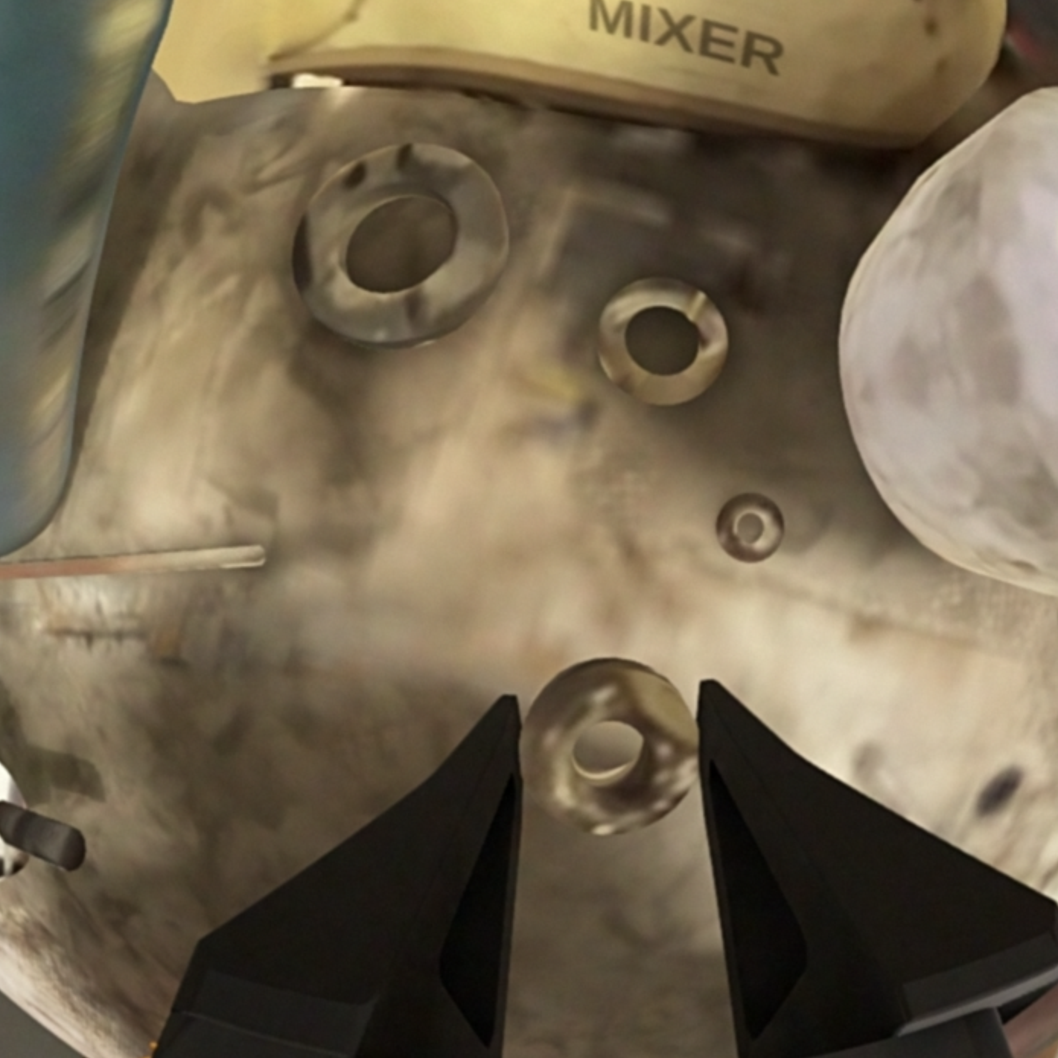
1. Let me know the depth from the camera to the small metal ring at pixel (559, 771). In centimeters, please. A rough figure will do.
approximately 11 centimeters
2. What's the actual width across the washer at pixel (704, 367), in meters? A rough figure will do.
approximately 0.03 meters
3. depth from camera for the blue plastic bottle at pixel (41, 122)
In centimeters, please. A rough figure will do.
approximately 7 centimeters
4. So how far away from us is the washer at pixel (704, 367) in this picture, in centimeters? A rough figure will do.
approximately 15 centimeters
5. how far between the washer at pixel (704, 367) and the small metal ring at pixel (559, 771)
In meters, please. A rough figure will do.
approximately 0.10 meters
